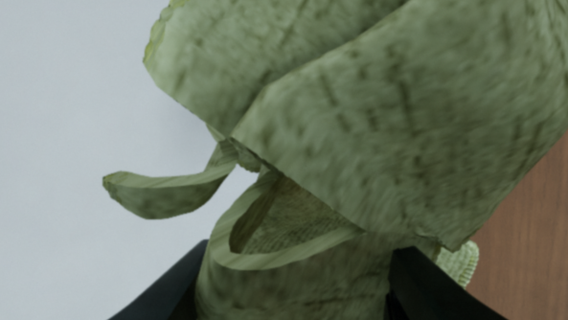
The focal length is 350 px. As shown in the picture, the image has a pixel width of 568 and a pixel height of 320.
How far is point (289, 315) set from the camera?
2.71 inches

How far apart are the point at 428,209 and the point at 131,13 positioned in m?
0.286

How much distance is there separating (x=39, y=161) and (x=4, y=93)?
4.7 cm

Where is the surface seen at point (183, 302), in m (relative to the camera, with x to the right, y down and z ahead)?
(-0.017, 0.025, 0.062)

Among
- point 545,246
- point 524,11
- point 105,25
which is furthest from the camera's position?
point 105,25

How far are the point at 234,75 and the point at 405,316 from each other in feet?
0.212

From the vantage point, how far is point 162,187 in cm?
7.1

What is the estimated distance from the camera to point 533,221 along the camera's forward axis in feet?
0.736

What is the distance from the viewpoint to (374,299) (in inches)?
3.18

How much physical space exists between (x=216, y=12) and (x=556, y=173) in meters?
0.234

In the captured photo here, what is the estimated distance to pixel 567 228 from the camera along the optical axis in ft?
0.692

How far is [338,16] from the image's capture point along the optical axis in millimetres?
64

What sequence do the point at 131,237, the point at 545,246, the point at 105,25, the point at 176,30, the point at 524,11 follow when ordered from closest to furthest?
the point at 524,11
the point at 176,30
the point at 545,246
the point at 105,25
the point at 131,237

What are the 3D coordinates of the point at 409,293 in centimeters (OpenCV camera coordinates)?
(2.3, 2.5, 6.3)

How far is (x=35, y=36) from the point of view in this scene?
24.4 centimetres

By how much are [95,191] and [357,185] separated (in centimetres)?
26.6

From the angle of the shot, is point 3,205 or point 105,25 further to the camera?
point 105,25

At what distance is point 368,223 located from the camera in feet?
0.211

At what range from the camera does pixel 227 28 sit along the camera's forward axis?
0.069m

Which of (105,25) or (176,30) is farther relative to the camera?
(105,25)

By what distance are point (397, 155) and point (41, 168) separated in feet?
0.878

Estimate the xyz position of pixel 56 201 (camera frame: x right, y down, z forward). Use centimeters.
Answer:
(-15.9, 3.0, 25.9)

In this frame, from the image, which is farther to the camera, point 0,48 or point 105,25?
point 105,25
